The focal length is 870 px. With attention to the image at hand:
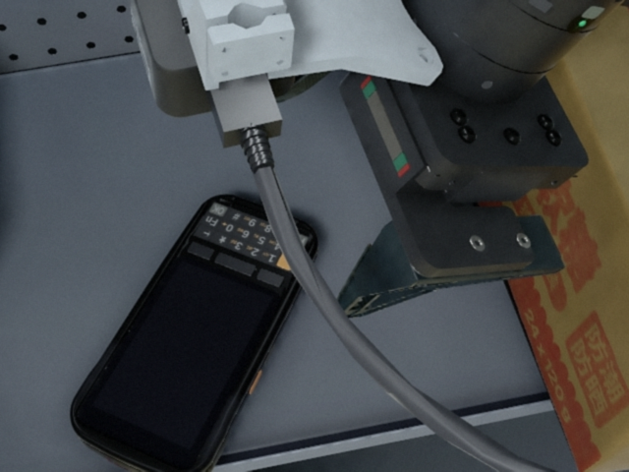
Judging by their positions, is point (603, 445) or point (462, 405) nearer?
point (603, 445)

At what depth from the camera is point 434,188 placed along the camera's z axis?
0.819 feet

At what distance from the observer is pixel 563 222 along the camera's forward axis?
399 millimetres

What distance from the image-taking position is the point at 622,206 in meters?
0.346

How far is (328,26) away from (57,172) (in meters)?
0.318

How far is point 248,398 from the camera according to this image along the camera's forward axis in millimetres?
434

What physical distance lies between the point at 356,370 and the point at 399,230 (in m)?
0.202

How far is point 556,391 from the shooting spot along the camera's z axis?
421 mm

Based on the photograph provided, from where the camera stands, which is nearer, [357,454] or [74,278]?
[74,278]

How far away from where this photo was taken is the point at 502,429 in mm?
892

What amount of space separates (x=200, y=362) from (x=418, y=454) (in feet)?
1.687

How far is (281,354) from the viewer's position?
446 millimetres

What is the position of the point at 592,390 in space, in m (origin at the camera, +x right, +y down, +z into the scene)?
(0.123, 0.069, 0.388)

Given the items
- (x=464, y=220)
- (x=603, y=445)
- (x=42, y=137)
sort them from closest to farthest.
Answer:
(x=464, y=220)
(x=603, y=445)
(x=42, y=137)

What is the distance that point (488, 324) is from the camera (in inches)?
17.89

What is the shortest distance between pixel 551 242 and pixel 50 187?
0.317 metres

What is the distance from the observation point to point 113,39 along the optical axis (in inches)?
22.47

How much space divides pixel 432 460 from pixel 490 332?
45.9cm

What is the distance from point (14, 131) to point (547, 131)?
0.361m

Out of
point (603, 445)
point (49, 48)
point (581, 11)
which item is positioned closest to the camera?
point (581, 11)

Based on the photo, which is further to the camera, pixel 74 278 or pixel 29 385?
pixel 74 278

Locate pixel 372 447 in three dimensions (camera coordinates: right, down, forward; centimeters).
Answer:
(5.9, 21.5, 88.2)

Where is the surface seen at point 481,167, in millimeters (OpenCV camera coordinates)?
(47, -19, 247)
